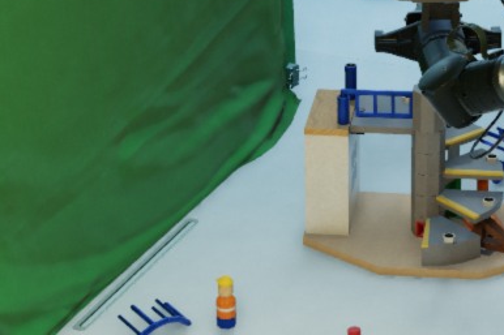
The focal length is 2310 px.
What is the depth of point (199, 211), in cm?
290.4
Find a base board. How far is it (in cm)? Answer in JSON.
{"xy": [370, 236], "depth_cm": 281.6}
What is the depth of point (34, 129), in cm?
256.7
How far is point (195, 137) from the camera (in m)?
2.93
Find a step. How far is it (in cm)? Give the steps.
Location: (455, 240)
Edge pixels: (423, 238), (480, 238)
Apparent size = 480 - 423 = 57 px
Real size ~ 6.8 cm
Distance = focal length * real size / apparent size = 2310 * 6.8 / 57 = 275.6 cm
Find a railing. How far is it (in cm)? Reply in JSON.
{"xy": [175, 313], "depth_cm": 264.9}
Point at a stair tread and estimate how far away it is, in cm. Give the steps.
Location: (479, 205)
Edge pixels: (411, 204), (500, 208)
Apparent size = sqrt((500 - 411)**2 + (208 - 204)**2) = 89 px
Real size ~ 11.0 cm
Distance = focal length * real size / apparent size = 2310 * 11.0 / 89 = 285.5 cm
